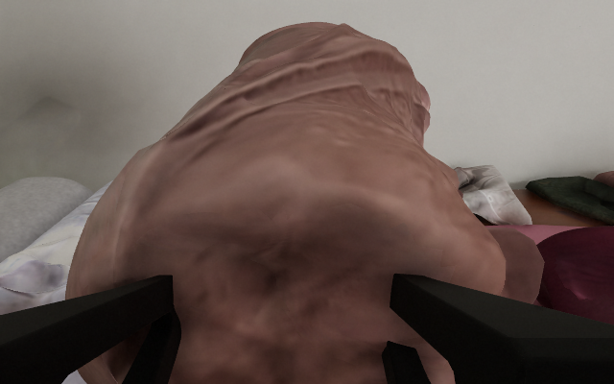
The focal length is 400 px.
- If I'm looking through this camera, how far away is the dark green towel at <589, 203>?
[a] 11.8 inches
[b] 52.9 inches
[c] 25.0 inches
- c
- Depth check: which is nearer the camera, the point at <1, 192> or the point at <323, 84>?
[a] the point at <323, 84>
[b] the point at <1, 192>
- a
- How much farther away does the point at <3, 312> sit than the point at <367, 280>?
[a] 6.3 inches
[b] 13.6 inches
- a
- nearer the camera? the point at <241, 88> or the point at <98, 315>
[a] the point at <241, 88>
[b] the point at <98, 315>
- b
- What's the distance to the point at <92, 371> from the camera position?
[a] 43.5 inches
[b] 10.1 inches
[c] 4.9 inches
[d] 20.9 inches
- c
